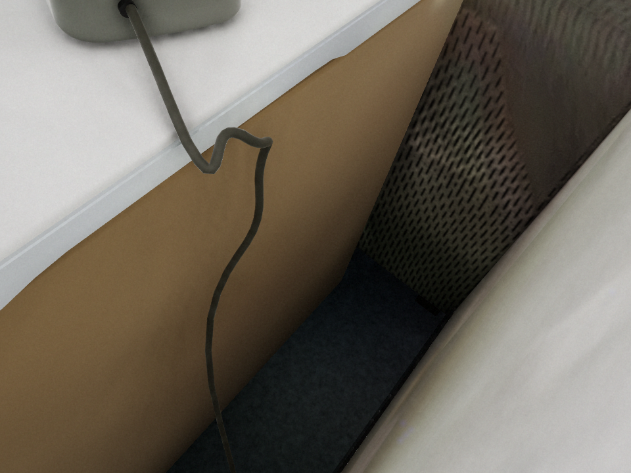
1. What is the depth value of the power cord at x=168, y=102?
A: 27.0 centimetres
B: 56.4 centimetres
A: 27.0 centimetres
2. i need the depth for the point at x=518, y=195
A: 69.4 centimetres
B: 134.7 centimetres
A: 69.4 centimetres
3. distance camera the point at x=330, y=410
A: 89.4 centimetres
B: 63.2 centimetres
A: 89.4 centimetres
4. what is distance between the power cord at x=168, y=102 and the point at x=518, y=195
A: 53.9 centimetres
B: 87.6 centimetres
A: 53.9 centimetres
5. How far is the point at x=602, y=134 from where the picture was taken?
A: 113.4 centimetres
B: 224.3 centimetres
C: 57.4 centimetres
C: 57.4 centimetres
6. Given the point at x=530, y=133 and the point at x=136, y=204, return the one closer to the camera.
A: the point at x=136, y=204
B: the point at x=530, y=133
A: the point at x=136, y=204
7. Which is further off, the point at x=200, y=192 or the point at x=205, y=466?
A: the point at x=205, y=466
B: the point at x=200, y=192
A: the point at x=205, y=466
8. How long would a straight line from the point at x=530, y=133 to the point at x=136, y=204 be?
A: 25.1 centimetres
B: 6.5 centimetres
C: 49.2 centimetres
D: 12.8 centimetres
C: 49.2 centimetres
